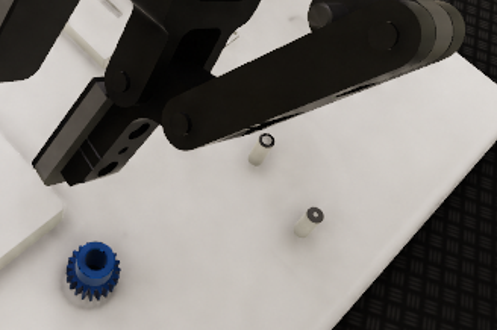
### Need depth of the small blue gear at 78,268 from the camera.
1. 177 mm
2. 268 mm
2

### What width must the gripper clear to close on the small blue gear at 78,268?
22 mm

